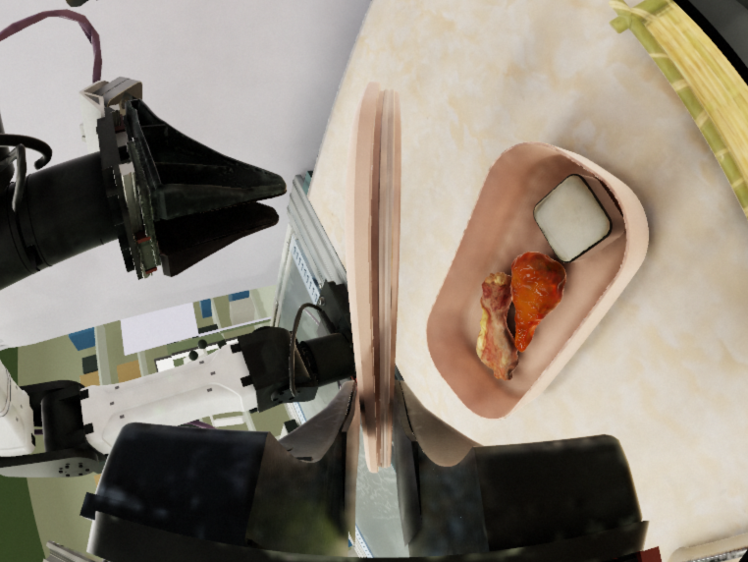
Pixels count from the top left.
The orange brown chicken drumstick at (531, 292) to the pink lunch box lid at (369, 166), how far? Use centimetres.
17.5 cm
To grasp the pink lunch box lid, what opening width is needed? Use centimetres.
1.2 cm
